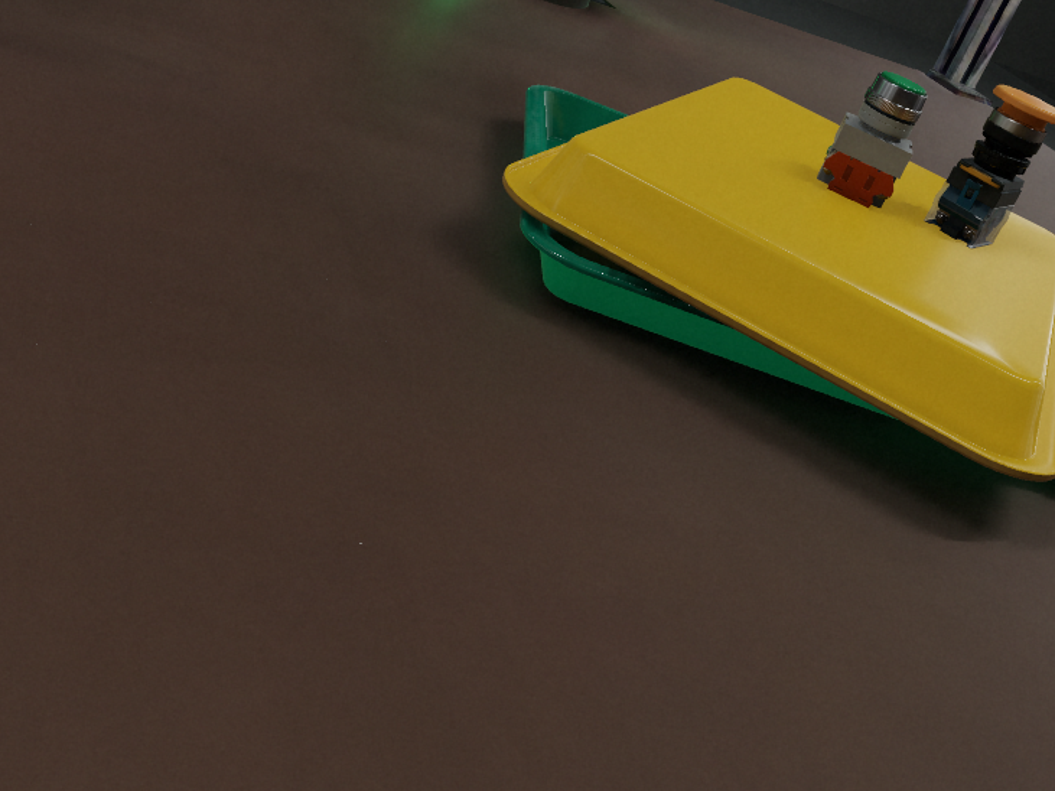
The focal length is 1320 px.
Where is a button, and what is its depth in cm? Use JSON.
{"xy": [999, 160], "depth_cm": 65.6}
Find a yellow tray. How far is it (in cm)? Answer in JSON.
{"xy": [961, 318], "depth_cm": 55.4}
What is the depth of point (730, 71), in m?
1.150
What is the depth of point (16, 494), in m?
0.331
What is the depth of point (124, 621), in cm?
30.7
